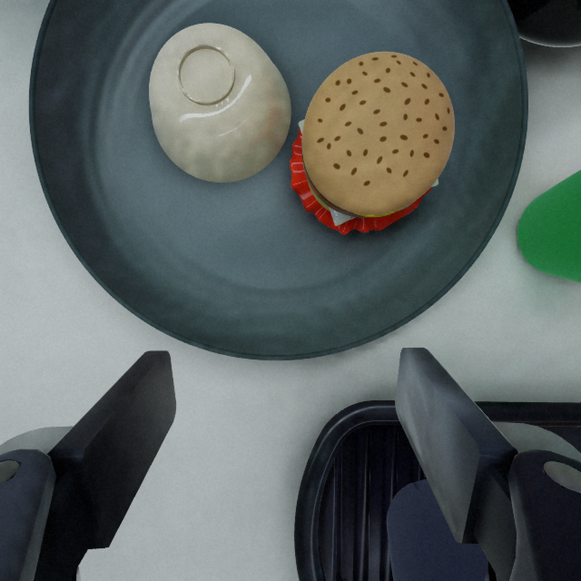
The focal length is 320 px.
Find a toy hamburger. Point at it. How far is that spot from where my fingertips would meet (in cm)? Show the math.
Where the fingertips would meet: at (286, 371), depth ~ 9.4 cm
Toy hamburger: at (364, 162), depth ~ 12.8 cm
Ahead = object depth - fingertip depth = 12.8 - 9.4 = 3.4 cm
Right of the fingertips ~ 3.1 cm
Down from the fingertips ~ -7.6 cm
Straight-line distance = sqrt(ahead**2 + right**2 + down**2) = sqrt(3.4**2 + 3.1**2 + (-7.6)**2) = 8.9 cm
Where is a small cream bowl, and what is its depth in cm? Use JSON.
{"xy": [202, 103], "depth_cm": 15.2}
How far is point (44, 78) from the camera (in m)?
0.161
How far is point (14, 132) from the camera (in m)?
0.194
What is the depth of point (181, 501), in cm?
20.6
